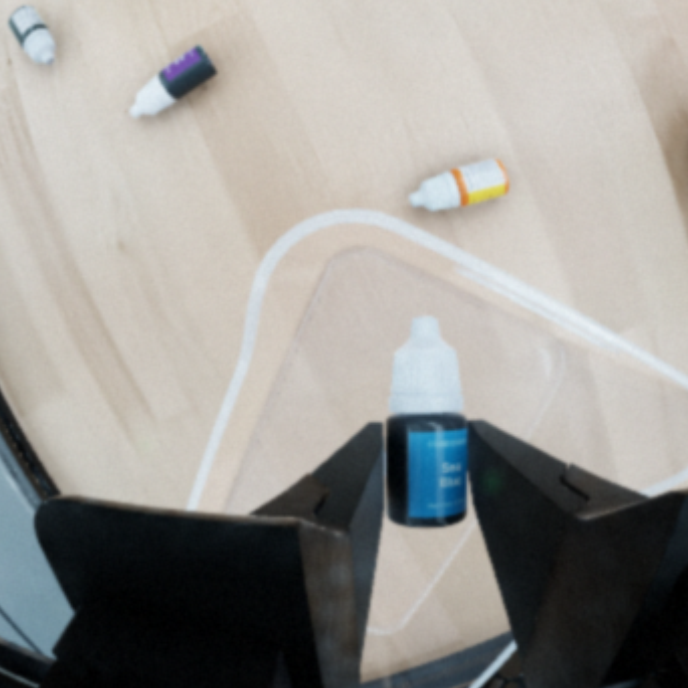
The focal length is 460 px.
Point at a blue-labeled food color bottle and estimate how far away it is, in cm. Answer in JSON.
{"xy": [439, 493], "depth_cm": 9.4}
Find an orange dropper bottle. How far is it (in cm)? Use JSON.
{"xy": [483, 176], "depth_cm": 20.3}
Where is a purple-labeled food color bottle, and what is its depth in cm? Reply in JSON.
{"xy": [178, 87], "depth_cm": 18.6}
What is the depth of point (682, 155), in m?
0.227
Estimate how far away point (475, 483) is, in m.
0.095
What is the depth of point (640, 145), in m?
0.224
